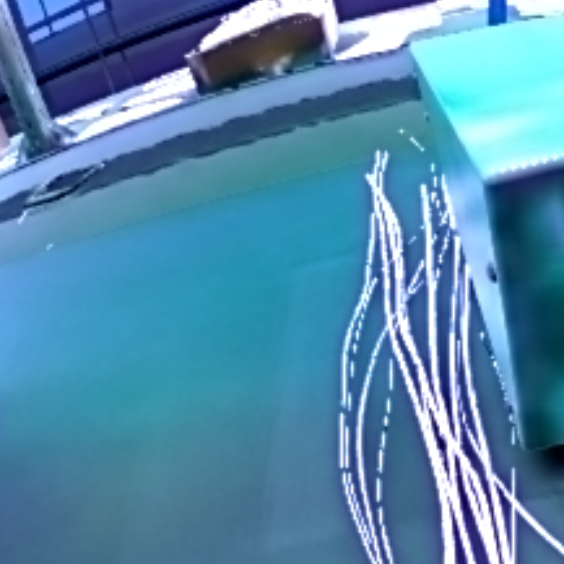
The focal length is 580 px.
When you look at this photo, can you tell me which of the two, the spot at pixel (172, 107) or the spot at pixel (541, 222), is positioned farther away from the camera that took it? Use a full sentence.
Between the spot at pixel (541, 222) and the spot at pixel (172, 107), the one that lies farther from the camera is the spot at pixel (172, 107).

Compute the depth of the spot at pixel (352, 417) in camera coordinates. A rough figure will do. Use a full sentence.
In camera coordinates, the spot at pixel (352, 417) has a depth of 0.20 m.

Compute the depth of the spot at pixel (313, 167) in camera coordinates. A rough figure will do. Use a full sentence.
Along the camera's viewing axis, the spot at pixel (313, 167) is 0.43 m out.

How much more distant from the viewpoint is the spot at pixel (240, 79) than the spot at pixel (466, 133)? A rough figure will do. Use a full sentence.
How much farther the spot at pixel (240, 79) is than the spot at pixel (466, 133) from the camera: 0.65 m.

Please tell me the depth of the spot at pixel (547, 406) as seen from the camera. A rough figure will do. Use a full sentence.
The distance from the camera to the spot at pixel (547, 406) comes out to 0.14 m.

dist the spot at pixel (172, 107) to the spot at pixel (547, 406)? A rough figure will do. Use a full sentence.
The distance separating the spot at pixel (172, 107) and the spot at pixel (547, 406) is roughly 0.76 m.

